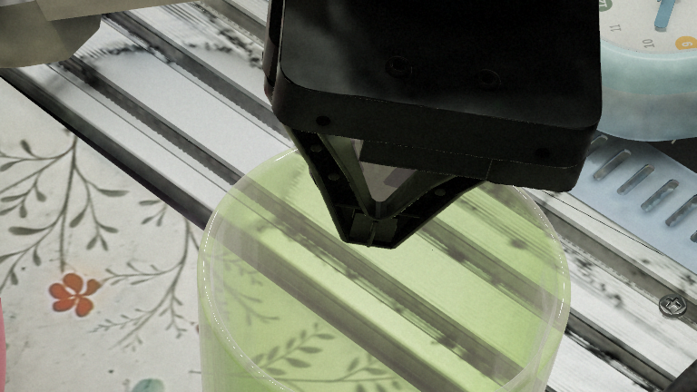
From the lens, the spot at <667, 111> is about 78.1 centimetres away.
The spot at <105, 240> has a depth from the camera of 78.1 centimetres.
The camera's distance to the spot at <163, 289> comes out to 76.4 centimetres.
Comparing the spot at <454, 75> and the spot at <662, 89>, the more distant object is the spot at <662, 89>.
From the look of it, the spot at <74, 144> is 81.3 centimetres from the camera.
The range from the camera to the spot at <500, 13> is 45.2 centimetres.
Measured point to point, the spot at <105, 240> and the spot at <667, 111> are 20.2 centimetres apart.
